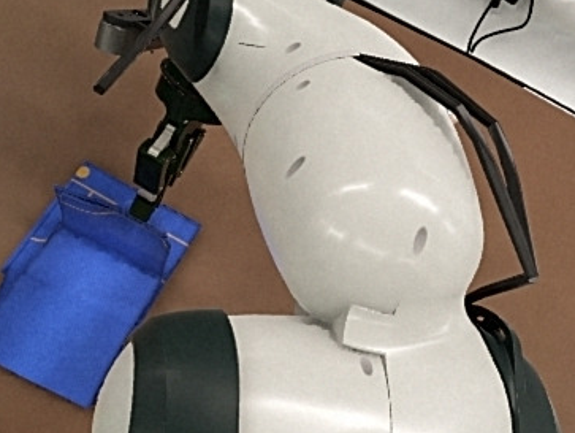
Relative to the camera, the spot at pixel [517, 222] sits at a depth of 32cm.
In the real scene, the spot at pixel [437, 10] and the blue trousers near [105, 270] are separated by 65cm, point to point.
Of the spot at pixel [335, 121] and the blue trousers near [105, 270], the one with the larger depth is the blue trousers near [105, 270].
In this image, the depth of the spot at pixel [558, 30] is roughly 116cm.
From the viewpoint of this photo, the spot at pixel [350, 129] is 32cm away.
